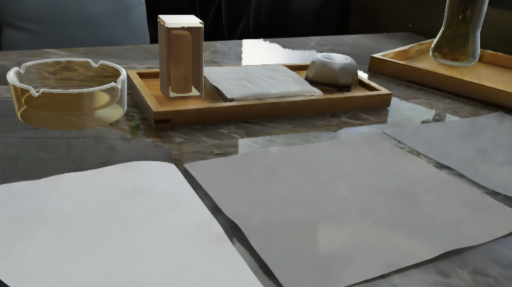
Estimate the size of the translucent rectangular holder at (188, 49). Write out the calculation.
Actual span ≈ 7.5 cm
Edges: (180, 26), (180, 99)
Span in the image = 99 − 26 = 73 px
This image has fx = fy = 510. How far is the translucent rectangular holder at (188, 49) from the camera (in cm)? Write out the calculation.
Depth = focal length × actual span / span in the image = 510 × 7.5 / 73 = 52.4 cm
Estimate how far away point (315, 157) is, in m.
0.47
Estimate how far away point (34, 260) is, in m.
0.31
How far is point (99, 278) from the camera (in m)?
0.30
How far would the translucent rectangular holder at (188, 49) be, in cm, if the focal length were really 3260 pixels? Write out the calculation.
Depth = focal length × actual span / span in the image = 3260 × 7.5 / 73 = 334.9 cm
